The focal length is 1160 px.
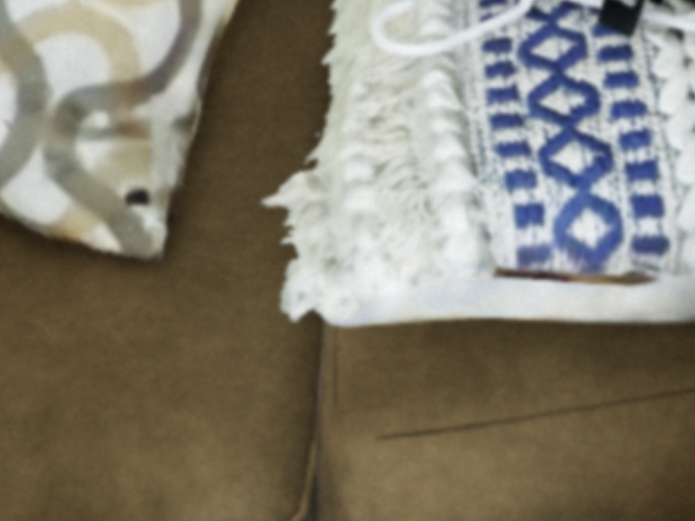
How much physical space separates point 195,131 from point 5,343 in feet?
0.735

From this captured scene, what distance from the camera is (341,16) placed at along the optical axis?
2.746 ft

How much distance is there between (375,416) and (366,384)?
0.025m

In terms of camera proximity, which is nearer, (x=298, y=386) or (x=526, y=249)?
(x=526, y=249)

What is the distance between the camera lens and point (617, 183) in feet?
1.937

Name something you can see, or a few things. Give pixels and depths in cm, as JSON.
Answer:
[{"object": "wavy patterned pillow", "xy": [82, 37], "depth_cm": 79.1}]

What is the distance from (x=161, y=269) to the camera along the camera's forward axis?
0.785m

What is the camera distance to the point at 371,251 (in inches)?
23.15

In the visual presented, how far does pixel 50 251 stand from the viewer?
80.8cm

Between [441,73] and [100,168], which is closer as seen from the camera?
[441,73]

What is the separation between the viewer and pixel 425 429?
2.199 feet

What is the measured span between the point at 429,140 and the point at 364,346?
16.6 cm

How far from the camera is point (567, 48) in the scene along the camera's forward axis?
0.647 m

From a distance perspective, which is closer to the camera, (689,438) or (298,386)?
(689,438)

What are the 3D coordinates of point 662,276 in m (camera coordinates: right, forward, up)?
(0.163, 0.597, -0.008)

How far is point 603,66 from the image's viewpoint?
633 mm

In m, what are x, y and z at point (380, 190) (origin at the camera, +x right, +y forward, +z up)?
(0.017, 0.602, 0.036)

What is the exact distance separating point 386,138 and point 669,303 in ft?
0.573
